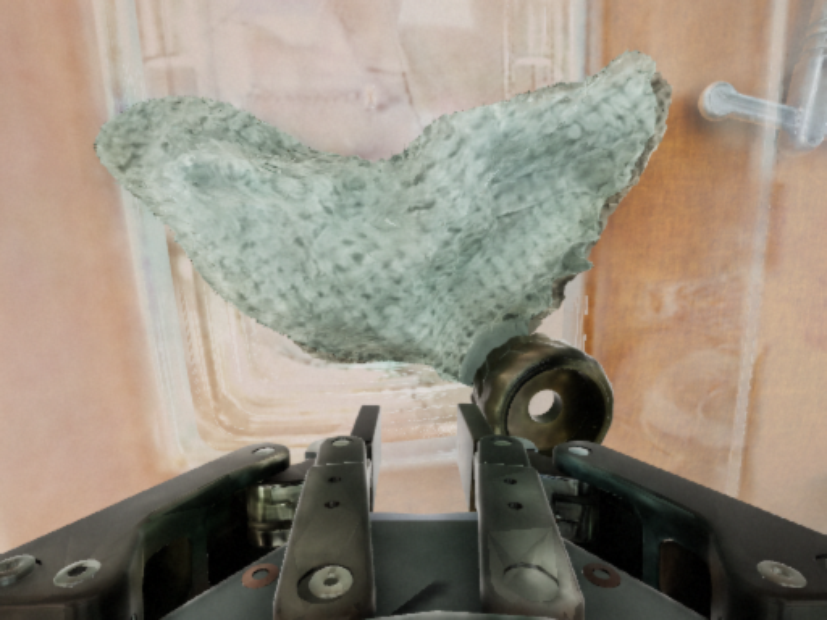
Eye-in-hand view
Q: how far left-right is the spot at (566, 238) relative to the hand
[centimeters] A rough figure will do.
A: 6 right
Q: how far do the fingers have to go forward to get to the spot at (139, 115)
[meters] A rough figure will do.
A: 0.01
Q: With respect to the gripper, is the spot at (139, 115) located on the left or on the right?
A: left
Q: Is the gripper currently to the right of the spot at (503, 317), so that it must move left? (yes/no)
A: no
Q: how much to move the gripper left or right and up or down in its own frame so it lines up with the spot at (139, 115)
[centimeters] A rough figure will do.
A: 11 left / 12 up
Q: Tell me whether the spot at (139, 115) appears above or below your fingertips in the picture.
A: above
